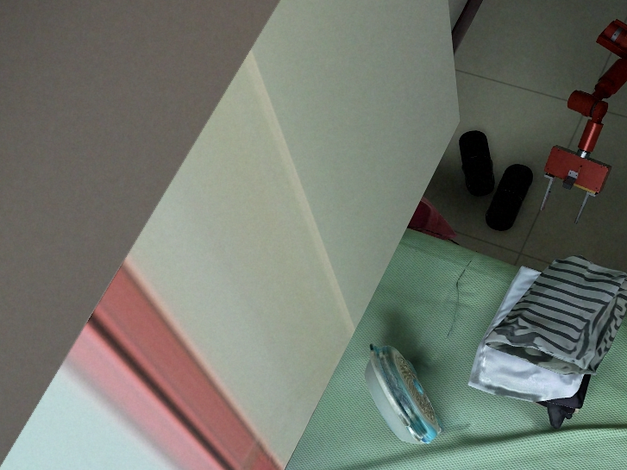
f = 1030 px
- the black slipper at [476, 168] → pixel [586, 199] length (meters): 0.6
- further back: the black slipper at [476, 168] or pixel [535, 309]: black slipper at [476, 168]
- the black folded garment at [559, 407]–pixel [555, 262] distance (meters): 0.4
